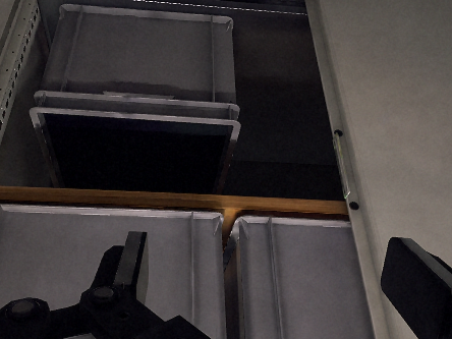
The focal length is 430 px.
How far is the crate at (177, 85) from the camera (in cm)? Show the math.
Real size ≈ 38.7 cm
Opposite edges: (33, 94), (236, 103)
Size in pixels = √((236 − 33)² + (103 − 94)²) = 203 px
Distance = focal length × real size ÷ size in pixels = 430 × 38.7 ÷ 203 = 82.0 cm
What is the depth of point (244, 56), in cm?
109.6
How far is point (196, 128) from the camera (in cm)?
85.6
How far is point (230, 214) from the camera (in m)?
0.71
